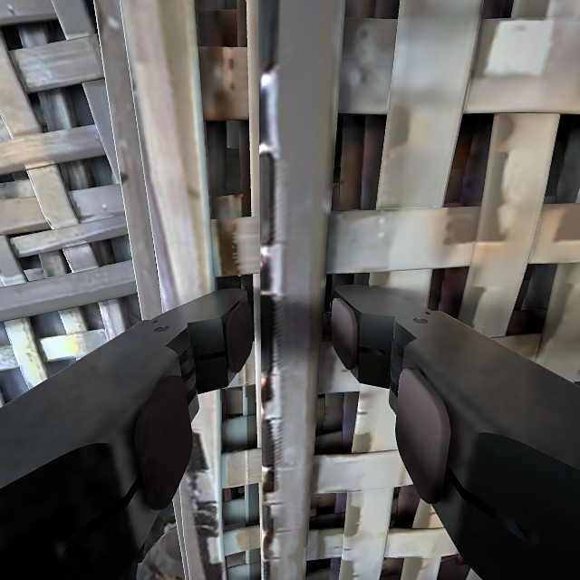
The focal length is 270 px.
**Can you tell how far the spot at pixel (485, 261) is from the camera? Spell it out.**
one hundred fifty-three millimetres

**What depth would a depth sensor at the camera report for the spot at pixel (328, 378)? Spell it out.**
one hundred seventy-five millimetres

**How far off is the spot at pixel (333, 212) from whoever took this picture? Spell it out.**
one hundred forty millimetres

